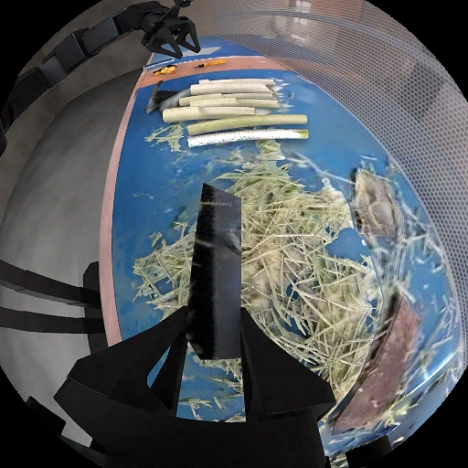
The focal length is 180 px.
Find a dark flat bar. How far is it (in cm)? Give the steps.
Location: (215, 250)
Endpoints: (191, 271), (241, 272)
Span in the image = sqrt((241 - 191)**2 + (272 - 271)**2) = 50 px
True span ~ 3.1 cm
Distance from the camera = focal length * true span / span in the image = 180 * 3.1 / 50 = 11.2 cm
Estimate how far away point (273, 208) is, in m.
0.230
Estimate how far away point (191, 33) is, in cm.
21.3
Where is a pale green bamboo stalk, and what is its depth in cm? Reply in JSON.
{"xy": [278, 120], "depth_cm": 29.9}
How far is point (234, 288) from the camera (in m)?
0.106
